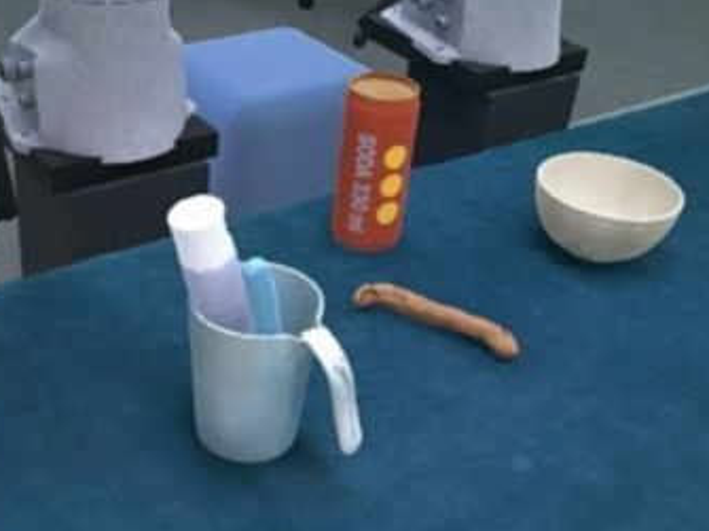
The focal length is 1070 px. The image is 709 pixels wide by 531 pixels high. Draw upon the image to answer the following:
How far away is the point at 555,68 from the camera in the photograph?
1.265m

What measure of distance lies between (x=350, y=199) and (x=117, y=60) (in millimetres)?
236

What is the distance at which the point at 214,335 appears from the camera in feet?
1.984

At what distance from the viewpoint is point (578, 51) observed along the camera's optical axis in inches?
50.22

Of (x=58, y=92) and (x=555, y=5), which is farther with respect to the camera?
(x=555, y=5)

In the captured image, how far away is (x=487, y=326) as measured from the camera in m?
0.788

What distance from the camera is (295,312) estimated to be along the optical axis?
670 millimetres

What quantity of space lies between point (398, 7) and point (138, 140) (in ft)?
1.690

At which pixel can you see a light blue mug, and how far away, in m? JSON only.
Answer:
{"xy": [259, 392], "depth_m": 0.624}

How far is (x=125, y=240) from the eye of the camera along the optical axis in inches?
38.75

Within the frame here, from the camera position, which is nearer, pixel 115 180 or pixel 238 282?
pixel 238 282

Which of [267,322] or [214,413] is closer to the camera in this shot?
[267,322]

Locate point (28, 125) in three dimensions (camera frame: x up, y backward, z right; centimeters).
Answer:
(12.9, -96.7, -29.9)

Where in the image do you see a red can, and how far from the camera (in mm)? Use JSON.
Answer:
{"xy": [371, 218], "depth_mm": 872}

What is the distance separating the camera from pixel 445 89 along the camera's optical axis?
1.261m

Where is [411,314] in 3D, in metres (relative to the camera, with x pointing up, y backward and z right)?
(-0.036, -0.810, 0.042)

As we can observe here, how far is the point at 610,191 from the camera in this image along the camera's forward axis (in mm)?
961

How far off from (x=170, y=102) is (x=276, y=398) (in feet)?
1.388

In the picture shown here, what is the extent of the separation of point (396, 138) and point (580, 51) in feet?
1.694
